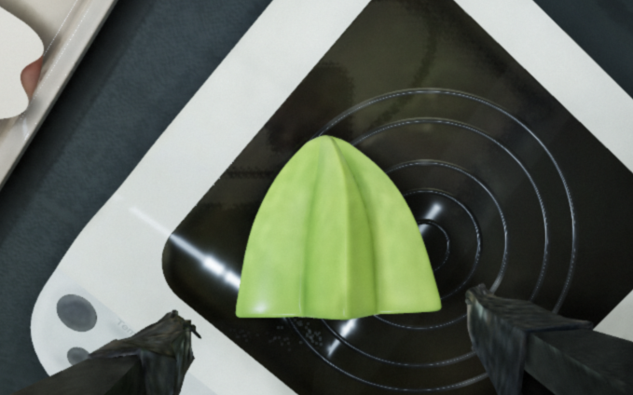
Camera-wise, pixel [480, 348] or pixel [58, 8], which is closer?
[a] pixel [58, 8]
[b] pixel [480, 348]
b
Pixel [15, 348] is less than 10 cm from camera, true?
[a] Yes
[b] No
b
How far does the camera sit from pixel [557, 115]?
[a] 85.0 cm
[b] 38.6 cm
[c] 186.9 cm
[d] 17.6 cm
d
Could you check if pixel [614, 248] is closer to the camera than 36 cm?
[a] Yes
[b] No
a
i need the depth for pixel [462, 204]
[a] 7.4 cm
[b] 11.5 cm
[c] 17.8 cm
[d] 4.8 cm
c
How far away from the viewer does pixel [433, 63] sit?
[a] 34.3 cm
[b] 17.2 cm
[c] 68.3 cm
b
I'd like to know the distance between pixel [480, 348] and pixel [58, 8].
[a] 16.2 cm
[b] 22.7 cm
a
